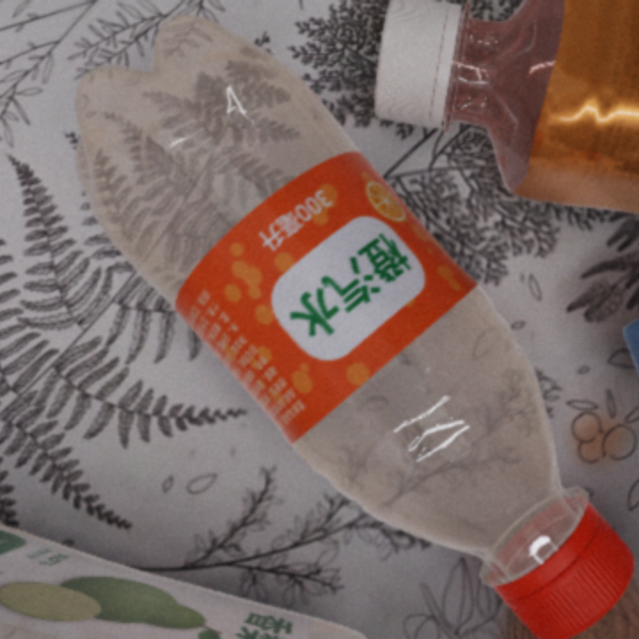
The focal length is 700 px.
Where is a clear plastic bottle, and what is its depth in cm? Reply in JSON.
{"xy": [267, 178], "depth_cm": 14.4}
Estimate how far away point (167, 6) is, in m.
0.213
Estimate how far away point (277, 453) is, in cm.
19.5
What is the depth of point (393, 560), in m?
0.190
